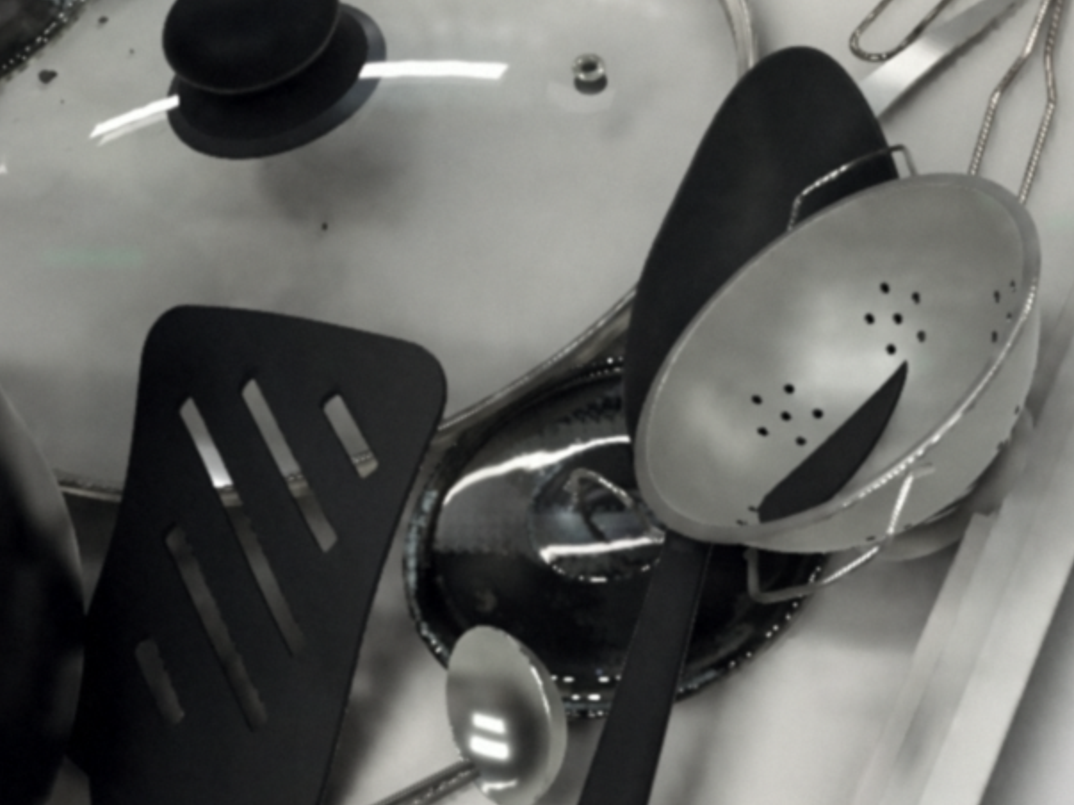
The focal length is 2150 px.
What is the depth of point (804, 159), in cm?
50.3
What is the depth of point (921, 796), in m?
0.403
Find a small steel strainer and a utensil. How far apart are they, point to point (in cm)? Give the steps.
Small steel strainer: at (880, 232), depth: about 47.4 cm
Utensil: at (296, 364), depth: about 46.5 cm
Difference across the image: about 13.0 cm
Depth difference = 47.4 - 46.5 = 0.9 cm
Total distance = sqrt(difference across the image^2 + depth difference^2) = sqrt(13.0^2 + 0.9^2) = 13.0 cm
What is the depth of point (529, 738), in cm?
44.2
